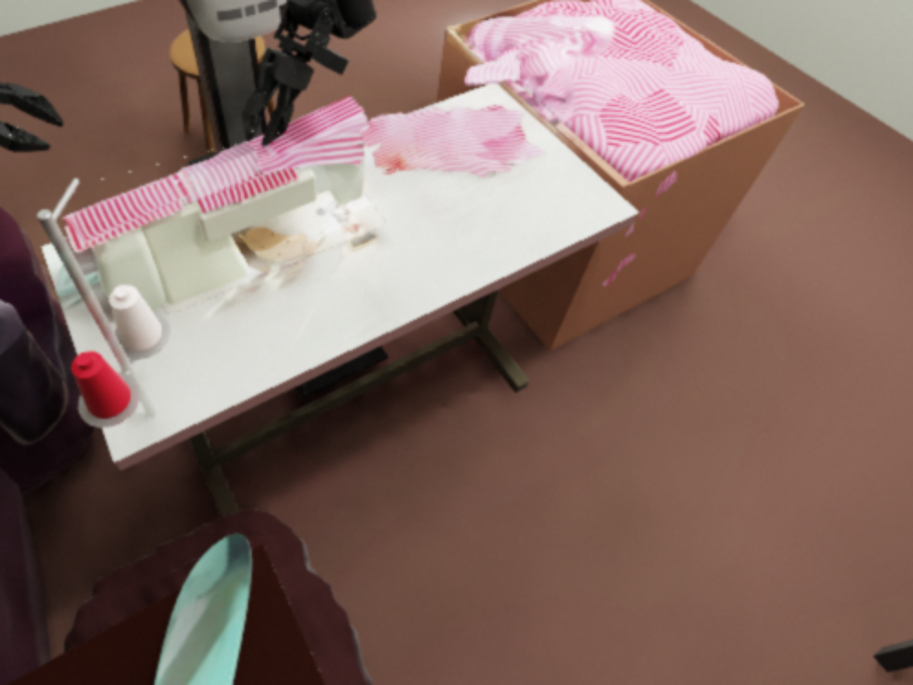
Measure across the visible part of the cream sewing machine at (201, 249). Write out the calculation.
Physical size ≈ 56.1 cm
Endpoints: (103, 291), (363, 182)
Size in the image = √((363 - 103)² + (291 - 182)²) = 282 px
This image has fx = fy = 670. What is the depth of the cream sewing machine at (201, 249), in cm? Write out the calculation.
Distance = focal length · physical size / size in the image = 670 · 56.1 / 282 = 133.3 cm
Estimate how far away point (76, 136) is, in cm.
278.0
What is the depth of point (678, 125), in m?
1.656
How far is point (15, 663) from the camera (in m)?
1.413
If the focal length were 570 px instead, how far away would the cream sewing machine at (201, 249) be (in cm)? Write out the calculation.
Distance = focal length · physical size / size in the image = 570 · 56.1 / 282 = 113.4 cm
